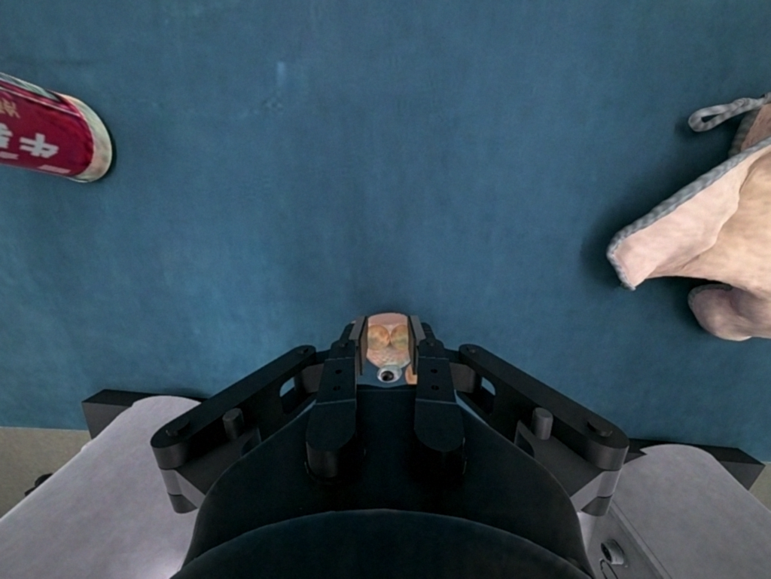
Question: How far is the red bottle from where the picture was taken? A rough figure will do. Write numbers in words.
Answer: Fifteen centimetres

Question: Vertical misalignment, gripper frame, to the red bottle: how much and which way? A rough figure will do. Write numbers in words.
Answer: Up thirteen centimetres

Question: Exercise: find the lateral displacement from the fingertips to the red bottle. A rough figure will do. Write numbers in words.
Answer: Left twenty-one centimetres

